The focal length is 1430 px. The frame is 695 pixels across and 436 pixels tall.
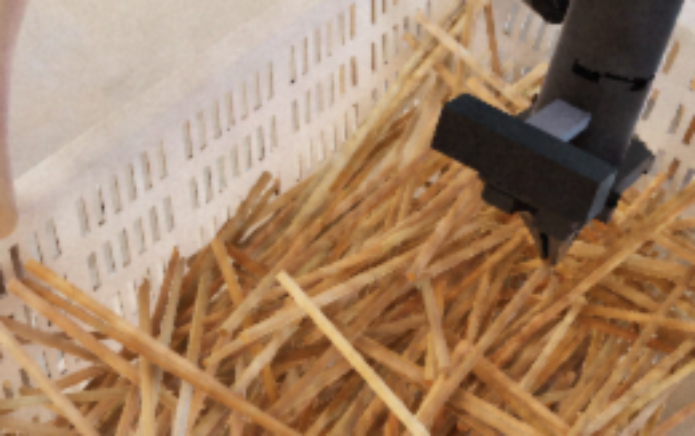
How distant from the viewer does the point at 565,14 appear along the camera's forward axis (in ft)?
2.594

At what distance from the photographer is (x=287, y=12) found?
0.872 meters

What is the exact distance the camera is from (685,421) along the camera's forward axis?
93.1 centimetres

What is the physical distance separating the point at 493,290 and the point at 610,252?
78mm

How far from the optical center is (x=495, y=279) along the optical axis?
0.905 metres

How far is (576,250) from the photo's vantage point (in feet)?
2.981

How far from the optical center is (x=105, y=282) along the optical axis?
0.826 metres

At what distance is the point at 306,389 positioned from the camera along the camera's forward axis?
79.3cm

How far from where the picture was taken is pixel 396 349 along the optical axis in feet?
2.883

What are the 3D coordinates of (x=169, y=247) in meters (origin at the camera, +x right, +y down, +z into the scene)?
(-0.104, 0.017, 0.861)

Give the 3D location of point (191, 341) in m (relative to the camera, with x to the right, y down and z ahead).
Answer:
(-0.084, 0.067, 0.796)

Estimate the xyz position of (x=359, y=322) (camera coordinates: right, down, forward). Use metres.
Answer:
(0.007, 0.060, 0.824)

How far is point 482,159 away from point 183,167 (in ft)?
0.667

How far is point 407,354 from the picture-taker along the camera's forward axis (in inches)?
33.45
